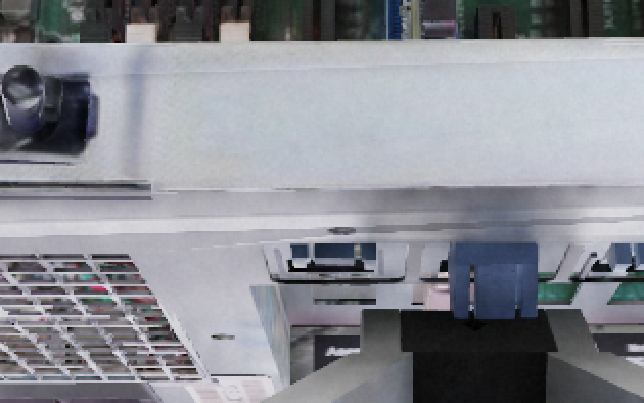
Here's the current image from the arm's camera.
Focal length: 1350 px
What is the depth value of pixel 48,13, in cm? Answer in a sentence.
From where the picture was taken, pixel 48,13 is about 31.9 centimeters away.
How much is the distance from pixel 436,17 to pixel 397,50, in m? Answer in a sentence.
Taking depth into account, pixel 436,17 and pixel 397,50 are 0.098 meters apart.
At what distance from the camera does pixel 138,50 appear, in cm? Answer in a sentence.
Relative to the camera, pixel 138,50 sits at a depth of 15.1 centimeters.
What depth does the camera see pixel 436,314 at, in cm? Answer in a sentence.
From the viewpoint of this photo, pixel 436,314 is 17.4 centimeters away.
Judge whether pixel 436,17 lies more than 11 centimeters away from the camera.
yes
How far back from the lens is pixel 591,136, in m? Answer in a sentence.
Measured from the camera, pixel 591,136 is 0.146 meters away.
